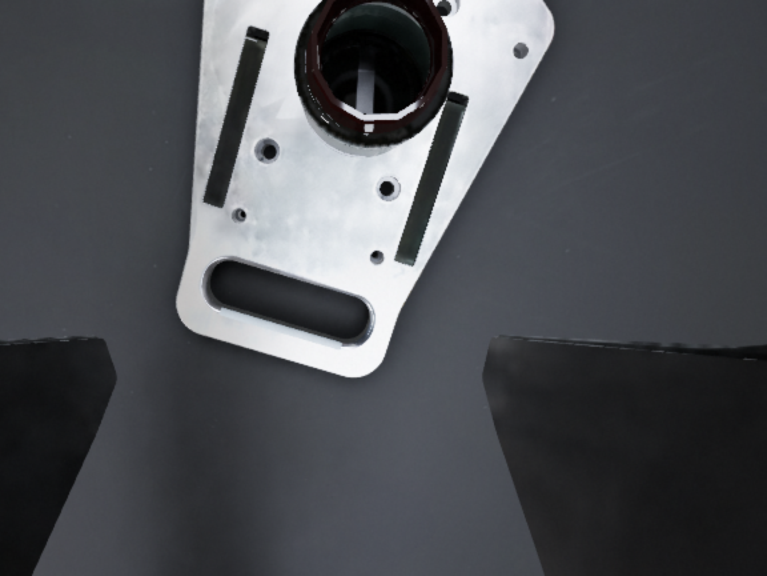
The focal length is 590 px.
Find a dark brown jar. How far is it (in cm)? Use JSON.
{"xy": [358, 87], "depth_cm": 31.3}
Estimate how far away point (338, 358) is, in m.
0.341
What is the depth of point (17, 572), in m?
0.085
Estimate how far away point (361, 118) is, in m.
0.207
